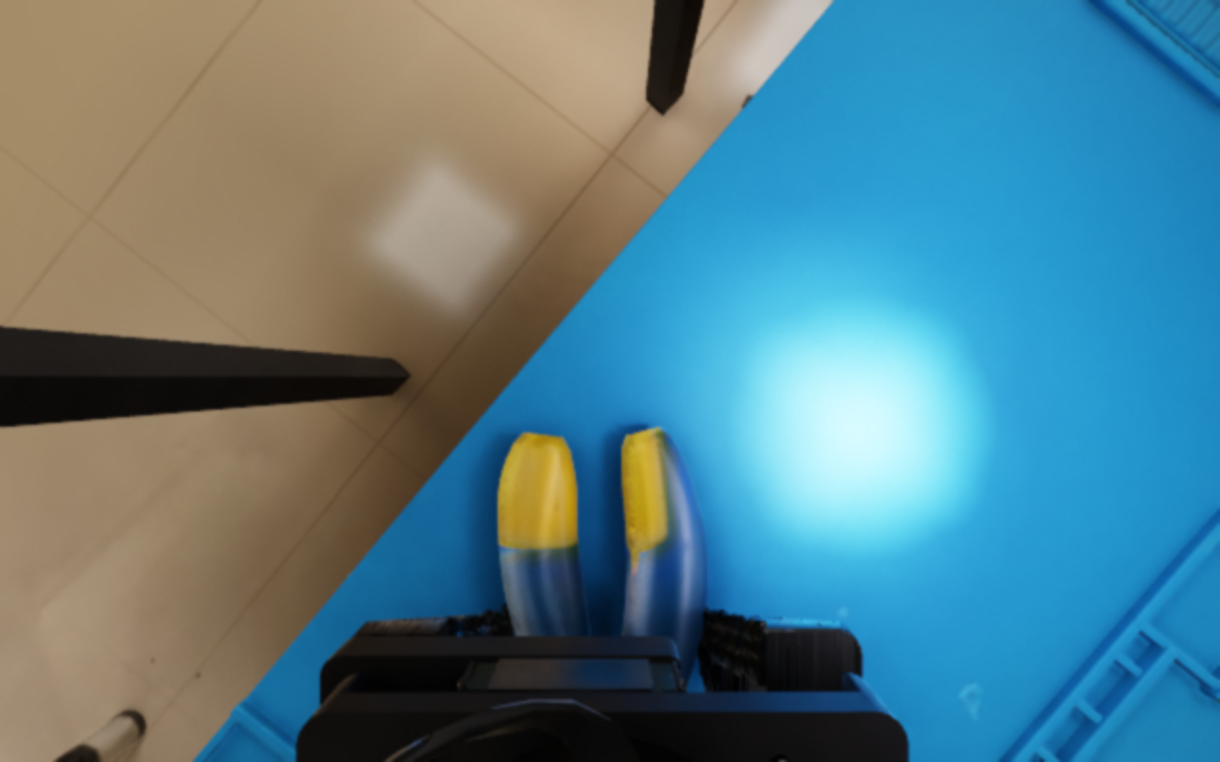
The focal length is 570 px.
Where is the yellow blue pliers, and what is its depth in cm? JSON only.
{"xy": [679, 538], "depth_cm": 17.9}
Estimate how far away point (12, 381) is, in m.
0.316
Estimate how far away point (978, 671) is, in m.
0.196
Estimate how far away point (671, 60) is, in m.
0.752
